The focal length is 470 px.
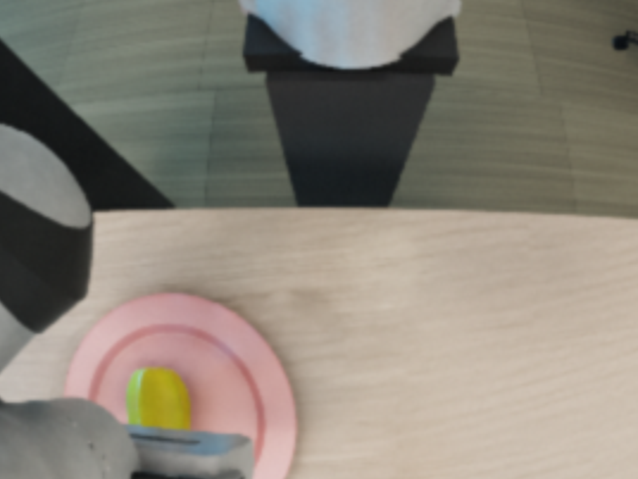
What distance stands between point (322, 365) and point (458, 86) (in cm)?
105.7

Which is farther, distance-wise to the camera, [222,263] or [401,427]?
[222,263]

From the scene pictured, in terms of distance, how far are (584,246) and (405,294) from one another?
20.8cm

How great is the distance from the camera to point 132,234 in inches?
18.36

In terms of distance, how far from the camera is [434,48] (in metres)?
0.343

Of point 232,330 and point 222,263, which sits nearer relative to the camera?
point 232,330

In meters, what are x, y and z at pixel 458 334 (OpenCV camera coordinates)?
(0.135, 0.092, 0.433)

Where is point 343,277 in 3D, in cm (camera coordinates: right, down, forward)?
(2.4, 3.7, 44.9)

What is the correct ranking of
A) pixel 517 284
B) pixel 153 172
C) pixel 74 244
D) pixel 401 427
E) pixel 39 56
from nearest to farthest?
pixel 74 244 → pixel 401 427 → pixel 517 284 → pixel 153 172 → pixel 39 56

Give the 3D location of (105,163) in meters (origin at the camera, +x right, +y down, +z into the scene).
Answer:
(-0.390, -0.144, 0.790)

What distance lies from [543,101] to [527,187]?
11.50 inches

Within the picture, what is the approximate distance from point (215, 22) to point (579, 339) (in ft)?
4.335

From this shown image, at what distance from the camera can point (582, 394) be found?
0.413 metres

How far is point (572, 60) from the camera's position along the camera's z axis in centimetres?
126.1

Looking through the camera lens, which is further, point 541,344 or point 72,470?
point 541,344

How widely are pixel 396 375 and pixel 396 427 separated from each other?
5.1 cm

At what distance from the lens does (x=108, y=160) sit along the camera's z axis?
800 millimetres

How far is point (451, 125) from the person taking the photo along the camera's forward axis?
121.4cm

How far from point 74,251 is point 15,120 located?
0.489 metres

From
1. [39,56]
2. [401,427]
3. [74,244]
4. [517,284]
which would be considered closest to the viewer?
[74,244]

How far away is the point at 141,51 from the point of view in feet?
4.289

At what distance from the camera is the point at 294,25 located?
327mm

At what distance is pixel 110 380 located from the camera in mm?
428
